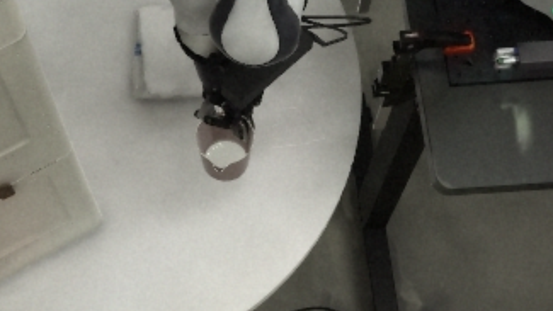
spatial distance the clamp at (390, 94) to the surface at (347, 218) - 90 cm.
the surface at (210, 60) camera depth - 110 cm.
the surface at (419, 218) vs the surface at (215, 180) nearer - The surface at (215, 180).
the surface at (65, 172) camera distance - 109 cm.
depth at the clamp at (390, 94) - 125 cm.
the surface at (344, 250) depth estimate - 208 cm.
